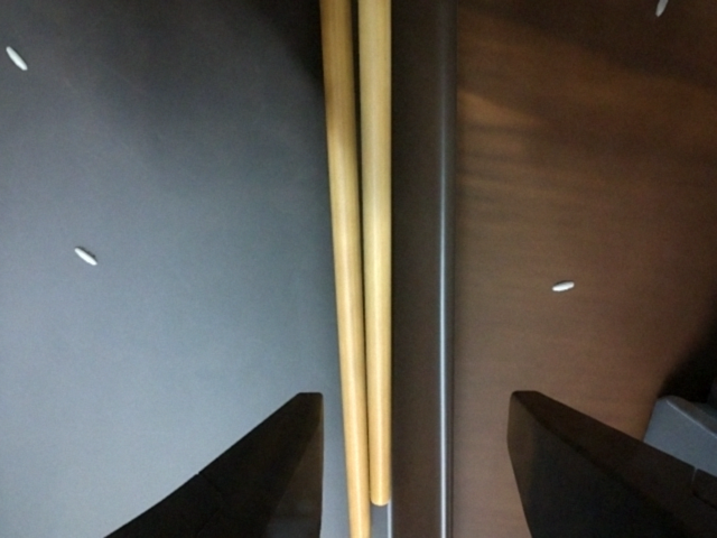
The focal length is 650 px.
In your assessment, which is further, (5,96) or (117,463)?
(117,463)

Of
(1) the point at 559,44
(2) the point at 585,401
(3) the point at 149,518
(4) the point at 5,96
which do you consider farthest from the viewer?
(2) the point at 585,401

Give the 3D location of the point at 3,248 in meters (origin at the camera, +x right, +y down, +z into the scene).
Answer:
(-0.087, -0.005, 0.161)

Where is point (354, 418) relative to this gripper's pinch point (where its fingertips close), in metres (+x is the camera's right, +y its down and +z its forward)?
(-0.011, 0.016, 0.071)

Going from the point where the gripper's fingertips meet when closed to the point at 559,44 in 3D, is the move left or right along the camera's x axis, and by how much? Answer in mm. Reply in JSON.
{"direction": "right", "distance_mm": 44}

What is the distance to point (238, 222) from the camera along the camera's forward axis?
0.168m

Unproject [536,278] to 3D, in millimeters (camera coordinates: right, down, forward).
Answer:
(52, 3, 190)

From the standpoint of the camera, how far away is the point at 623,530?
2.79 inches

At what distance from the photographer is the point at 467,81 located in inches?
6.77

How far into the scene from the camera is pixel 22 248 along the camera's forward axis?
0.531 ft

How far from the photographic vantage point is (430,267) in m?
0.165

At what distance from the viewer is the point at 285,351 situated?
0.588 ft

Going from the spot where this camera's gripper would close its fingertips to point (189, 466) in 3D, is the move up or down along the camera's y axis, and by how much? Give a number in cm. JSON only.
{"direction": "down", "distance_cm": 3.0}

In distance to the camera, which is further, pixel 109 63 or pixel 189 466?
pixel 189 466

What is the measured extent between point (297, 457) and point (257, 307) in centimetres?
10.0

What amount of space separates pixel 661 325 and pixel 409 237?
3.52 inches

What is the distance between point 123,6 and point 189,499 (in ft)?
0.409

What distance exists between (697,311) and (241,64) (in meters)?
0.153

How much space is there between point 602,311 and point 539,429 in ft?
0.378

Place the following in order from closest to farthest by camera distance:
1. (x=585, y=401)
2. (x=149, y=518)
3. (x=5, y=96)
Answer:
(x=149, y=518) < (x=5, y=96) < (x=585, y=401)

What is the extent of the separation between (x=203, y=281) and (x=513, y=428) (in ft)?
0.314

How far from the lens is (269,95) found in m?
0.161

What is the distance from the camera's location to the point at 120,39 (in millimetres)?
152

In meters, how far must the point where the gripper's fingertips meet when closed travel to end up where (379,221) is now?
0.064

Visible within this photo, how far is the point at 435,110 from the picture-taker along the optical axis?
0.154 metres

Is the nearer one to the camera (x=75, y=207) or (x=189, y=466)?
(x=75, y=207)

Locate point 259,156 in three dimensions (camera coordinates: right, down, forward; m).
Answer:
(-0.025, -0.028, 0.164)
